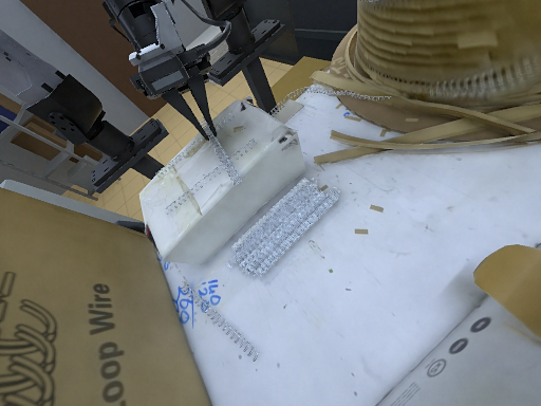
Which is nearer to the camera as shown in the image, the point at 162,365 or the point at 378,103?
the point at 162,365

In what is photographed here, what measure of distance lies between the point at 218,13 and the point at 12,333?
53.3 cm

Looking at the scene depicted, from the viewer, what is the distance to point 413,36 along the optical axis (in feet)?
0.816

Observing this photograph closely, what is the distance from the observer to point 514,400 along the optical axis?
0.310ft

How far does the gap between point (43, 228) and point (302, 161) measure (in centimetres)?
37.7

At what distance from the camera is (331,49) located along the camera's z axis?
1.600m

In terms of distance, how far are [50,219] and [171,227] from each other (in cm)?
16.6

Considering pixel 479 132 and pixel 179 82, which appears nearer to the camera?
pixel 179 82

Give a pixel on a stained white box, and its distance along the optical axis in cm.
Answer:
[219, 220], 28.3 cm

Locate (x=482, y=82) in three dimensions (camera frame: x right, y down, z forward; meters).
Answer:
(0.283, -0.160, 0.243)

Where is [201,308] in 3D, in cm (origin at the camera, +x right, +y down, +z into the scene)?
(-11.1, 16.9, 29.1)

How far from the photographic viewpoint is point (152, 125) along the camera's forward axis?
0.435 meters

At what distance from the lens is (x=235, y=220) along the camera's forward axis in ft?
1.018

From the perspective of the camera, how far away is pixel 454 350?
0.527ft

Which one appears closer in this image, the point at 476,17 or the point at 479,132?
the point at 476,17

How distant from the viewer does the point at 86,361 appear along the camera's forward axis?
17.0 centimetres

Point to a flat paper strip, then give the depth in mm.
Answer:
[426, 136], 281 mm

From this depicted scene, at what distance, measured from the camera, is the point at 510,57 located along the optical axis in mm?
212

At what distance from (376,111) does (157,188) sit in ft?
1.376

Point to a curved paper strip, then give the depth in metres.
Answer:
[321, 78], 0.430 metres
